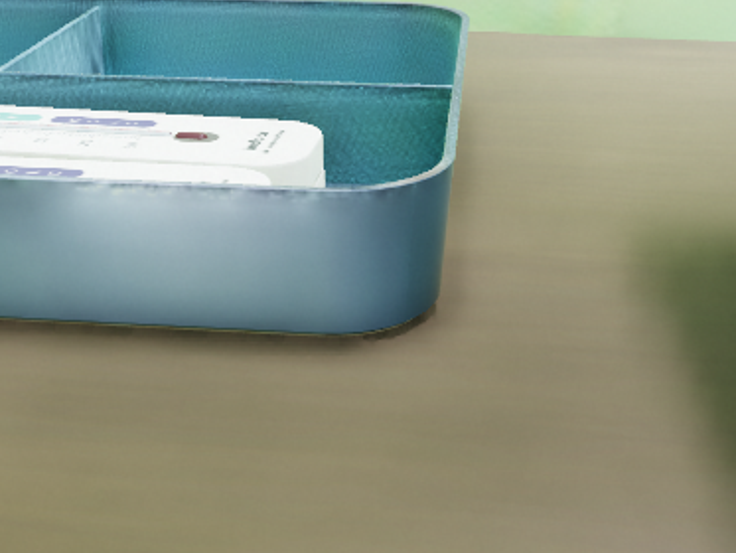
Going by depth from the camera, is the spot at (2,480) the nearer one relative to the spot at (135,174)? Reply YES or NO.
YES.
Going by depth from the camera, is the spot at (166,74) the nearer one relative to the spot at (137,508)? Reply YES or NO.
NO.
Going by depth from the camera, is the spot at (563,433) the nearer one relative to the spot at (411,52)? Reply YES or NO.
YES.
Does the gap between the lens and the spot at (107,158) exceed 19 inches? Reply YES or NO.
NO.
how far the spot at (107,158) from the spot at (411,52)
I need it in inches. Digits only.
4.9
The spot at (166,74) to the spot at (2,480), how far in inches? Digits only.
7.9
